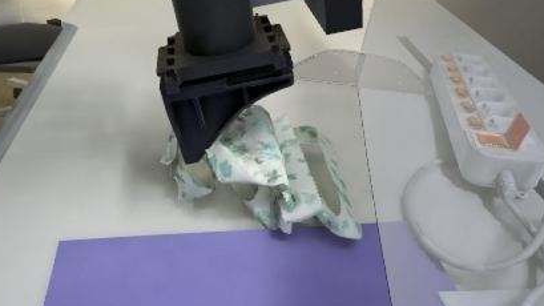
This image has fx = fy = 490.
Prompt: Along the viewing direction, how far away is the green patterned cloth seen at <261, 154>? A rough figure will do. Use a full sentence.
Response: In camera coordinates, the green patterned cloth seen at <261, 154> has a depth of 42cm.

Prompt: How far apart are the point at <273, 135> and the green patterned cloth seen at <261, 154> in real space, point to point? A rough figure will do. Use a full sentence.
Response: The distance separating the point at <273, 135> and the green patterned cloth seen at <261, 154> is roughly 3cm.

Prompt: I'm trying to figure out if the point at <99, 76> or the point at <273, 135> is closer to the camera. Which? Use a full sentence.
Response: In the depth comparison of the point at <99, 76> and the point at <273, 135>, the closer one is the point at <273, 135>.

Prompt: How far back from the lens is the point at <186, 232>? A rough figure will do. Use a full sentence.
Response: The point at <186, 232> sits 43cm from the camera.

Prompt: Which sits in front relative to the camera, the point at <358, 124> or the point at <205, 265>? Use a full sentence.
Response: Of the point at <358, 124> and the point at <205, 265>, the one in front from the camera's view is the point at <205, 265>.

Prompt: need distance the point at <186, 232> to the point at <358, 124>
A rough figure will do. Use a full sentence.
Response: The point at <186, 232> and the point at <358, 124> sit about 29cm from each other.

